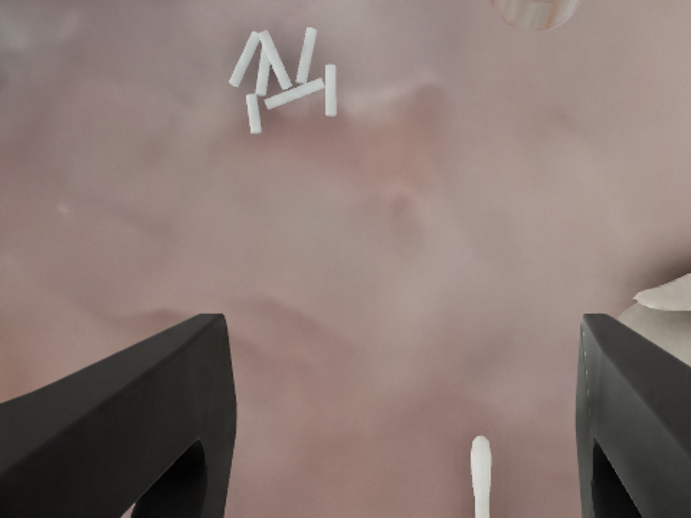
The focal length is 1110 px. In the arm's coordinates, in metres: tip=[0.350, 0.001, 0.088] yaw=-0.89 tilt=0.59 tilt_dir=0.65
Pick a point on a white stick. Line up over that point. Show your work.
White stick: at (481, 468)
Spot straight below the gripper: (420, 354)
Error right in the picture ≈ 0.012 m
Error up in the picture ≈ -0.023 m
Picture right, in the arm's axes = (cos(yaw), sin(yaw)) = (cos(-0.89), sin(-0.89)) = (0.629, -0.777)
Picture up, in the arm's axes = (-sin(yaw), cos(yaw)) = (0.777, 0.629)
Move = error right · picture right + error up · picture up = 0.012 · (0.629, -0.777) + (-0.023) · (0.777, 0.629) = (-0.010, -0.024) m
Goal = tip + move = (0.350, 0.001) + (-0.010, -0.024) = (0.340, -0.023) m
Distance to move = √((-0.010)² + (-0.024)²) = 0.026 m
Already lined up (within 0.02 m)? 0.026 ≥ 0.02, so no
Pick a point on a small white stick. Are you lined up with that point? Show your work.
Small white stick: at (288, 98)
Spot straight below the gripper: (420, 354)
Error right in the picture ≈ -0.028 m
Error up in the picture ≈ 0.054 m
Picture right, in the arm's axes = (cos(yaw), sin(yaw)) = (cos(-0.89), sin(-0.89)) = (0.629, -0.777)
Picture up, in the arm's axes = (-sin(yaw), cos(yaw)) = (0.777, 0.629)
Move = error right · picture right + error up · picture up = -0.028 · (0.629, -0.777) + 0.054 · (0.777, 0.629) = (0.024, 0.056) m
Goal = tip + move = (0.350, 0.001) + (0.024, 0.056) = (0.374, 0.057) m
Distance to move = √(0.024² + 0.056²) = 0.061 m
Lined up (within 0.02 m)? 0.061 ≥ 0.02, so no
